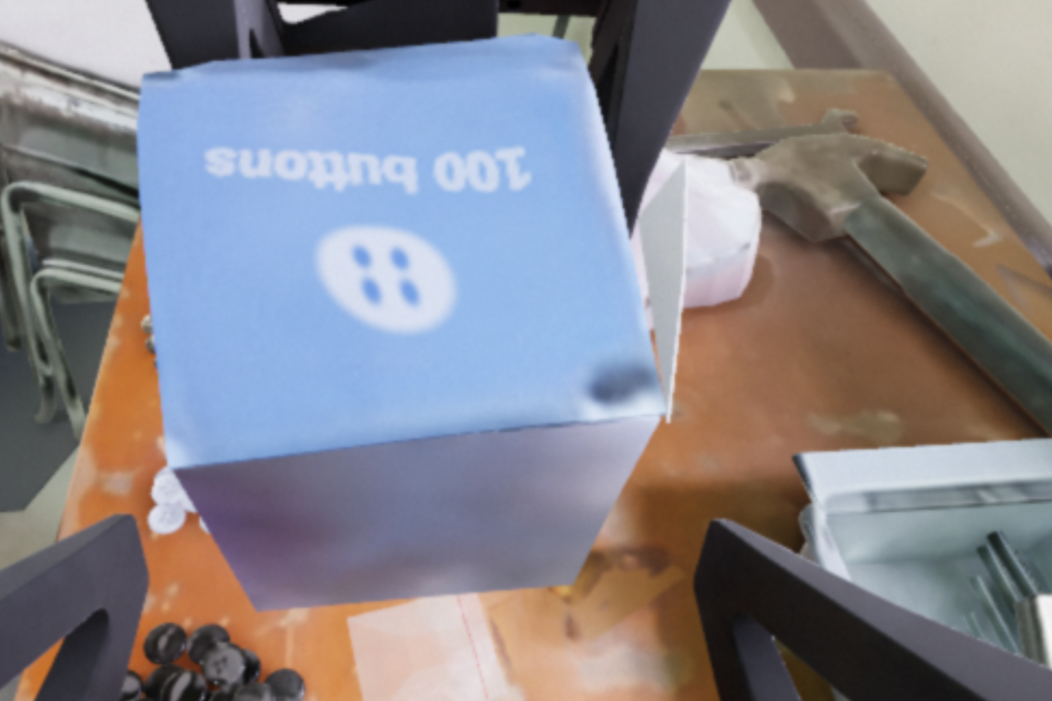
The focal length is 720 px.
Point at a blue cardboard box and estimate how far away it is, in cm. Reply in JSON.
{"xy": [478, 272], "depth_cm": 10.4}
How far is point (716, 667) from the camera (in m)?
0.110
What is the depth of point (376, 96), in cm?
11.6
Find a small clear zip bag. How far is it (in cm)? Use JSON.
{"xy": [434, 665], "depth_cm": 25.6}
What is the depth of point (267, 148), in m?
0.109
